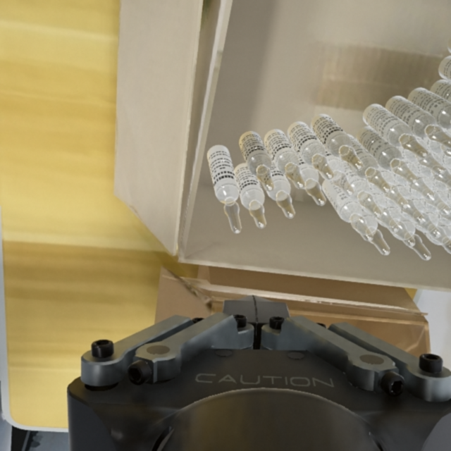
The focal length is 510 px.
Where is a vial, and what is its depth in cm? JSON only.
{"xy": [378, 123], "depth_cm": 37.1}
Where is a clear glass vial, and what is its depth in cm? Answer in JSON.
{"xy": [225, 187], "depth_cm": 35.8}
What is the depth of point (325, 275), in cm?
32.8
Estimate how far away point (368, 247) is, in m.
0.377
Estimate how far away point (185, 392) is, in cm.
11.7
